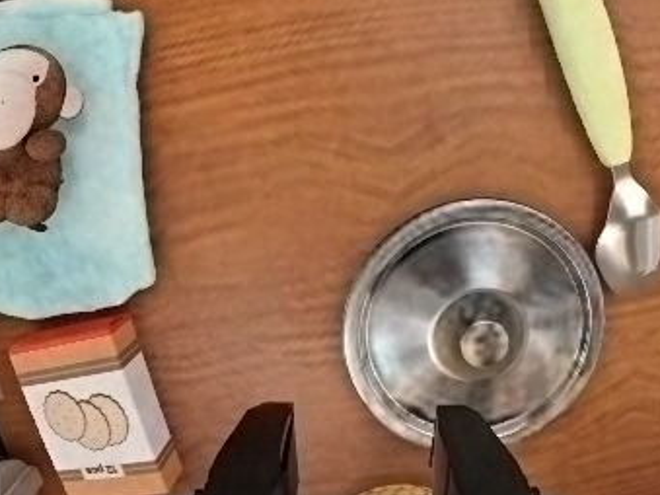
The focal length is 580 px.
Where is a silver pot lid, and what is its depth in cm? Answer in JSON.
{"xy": [483, 328], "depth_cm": 19.7}
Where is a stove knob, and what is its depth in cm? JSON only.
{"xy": [12, 482], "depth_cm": 21.4}
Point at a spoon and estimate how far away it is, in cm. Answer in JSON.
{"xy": [625, 236], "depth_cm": 18.8}
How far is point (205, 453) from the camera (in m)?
0.228
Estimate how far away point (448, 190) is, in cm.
19.6
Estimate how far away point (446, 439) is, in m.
0.147
